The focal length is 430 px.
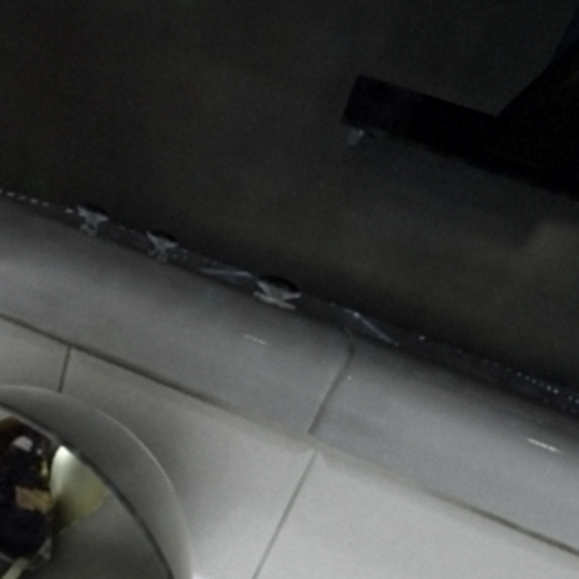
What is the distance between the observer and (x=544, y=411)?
17.1 centimetres

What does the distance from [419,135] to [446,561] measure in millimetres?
835

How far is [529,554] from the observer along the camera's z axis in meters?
0.162

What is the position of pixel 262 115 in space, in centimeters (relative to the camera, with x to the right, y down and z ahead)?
(-8.4, -34.0, 109.9)

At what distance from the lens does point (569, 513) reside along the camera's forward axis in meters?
0.161

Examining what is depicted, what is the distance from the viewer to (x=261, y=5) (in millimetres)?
1100

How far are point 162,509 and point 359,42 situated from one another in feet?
3.673

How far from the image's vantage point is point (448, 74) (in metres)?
1.089

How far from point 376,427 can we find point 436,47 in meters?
1.064

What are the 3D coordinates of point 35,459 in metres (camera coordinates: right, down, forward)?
(-0.103, 0.069, 0.147)

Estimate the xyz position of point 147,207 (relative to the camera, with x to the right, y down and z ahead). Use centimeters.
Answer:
(-36.3, -17.5, 110.6)

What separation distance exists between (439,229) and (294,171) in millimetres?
338

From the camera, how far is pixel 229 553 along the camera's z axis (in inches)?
6.51

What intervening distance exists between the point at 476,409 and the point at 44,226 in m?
0.178

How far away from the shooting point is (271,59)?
3.607 feet

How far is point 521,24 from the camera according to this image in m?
1.086

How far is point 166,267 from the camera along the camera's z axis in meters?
0.174
